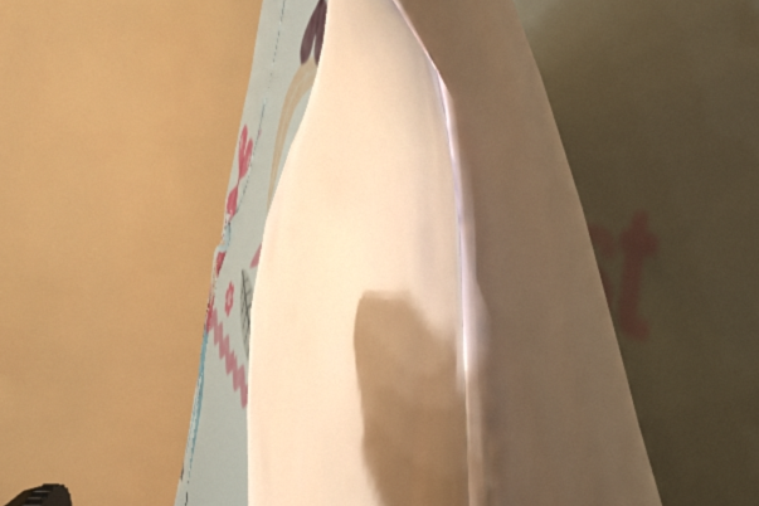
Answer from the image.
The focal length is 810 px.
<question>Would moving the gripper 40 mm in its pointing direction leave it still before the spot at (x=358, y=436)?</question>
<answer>No.</answer>
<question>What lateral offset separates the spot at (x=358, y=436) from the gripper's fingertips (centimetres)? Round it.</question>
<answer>Left by 1 cm.</answer>
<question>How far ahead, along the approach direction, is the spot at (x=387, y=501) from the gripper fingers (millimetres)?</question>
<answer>9 mm.</answer>
